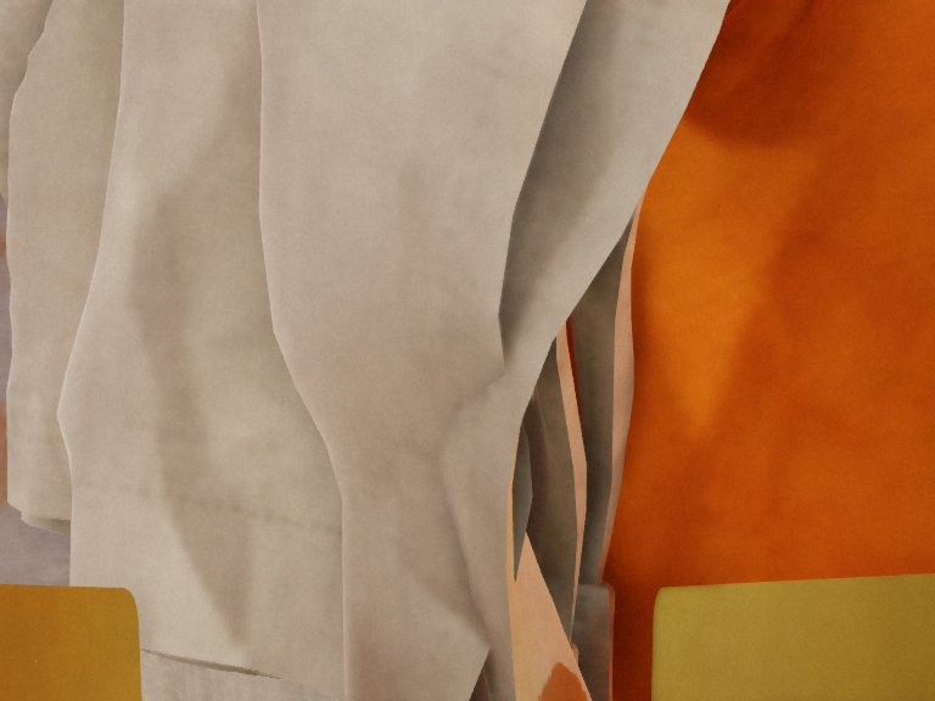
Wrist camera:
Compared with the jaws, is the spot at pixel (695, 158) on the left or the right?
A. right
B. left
A
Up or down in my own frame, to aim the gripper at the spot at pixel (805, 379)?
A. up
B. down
A
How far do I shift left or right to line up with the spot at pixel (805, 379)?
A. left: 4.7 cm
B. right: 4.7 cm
B
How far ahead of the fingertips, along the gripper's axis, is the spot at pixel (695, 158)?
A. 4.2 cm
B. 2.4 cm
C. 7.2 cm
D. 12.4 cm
A
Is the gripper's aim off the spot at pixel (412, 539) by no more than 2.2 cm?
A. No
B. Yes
B
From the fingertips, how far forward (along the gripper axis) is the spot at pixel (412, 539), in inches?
0.3 in
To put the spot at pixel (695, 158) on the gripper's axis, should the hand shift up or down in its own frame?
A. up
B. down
A
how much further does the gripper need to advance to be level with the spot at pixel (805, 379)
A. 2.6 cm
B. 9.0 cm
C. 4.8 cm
A
